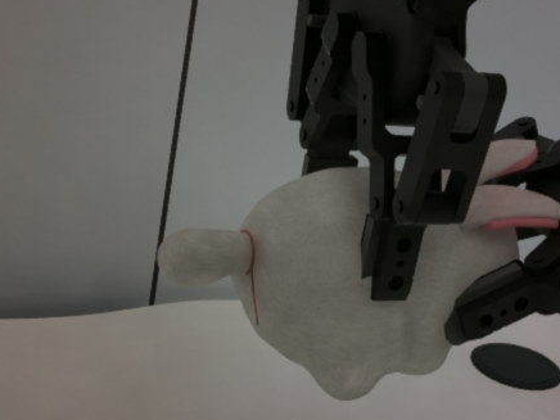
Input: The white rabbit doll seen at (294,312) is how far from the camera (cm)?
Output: 50.8
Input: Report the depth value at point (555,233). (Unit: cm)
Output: 54.0
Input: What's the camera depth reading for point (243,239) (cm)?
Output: 51.2
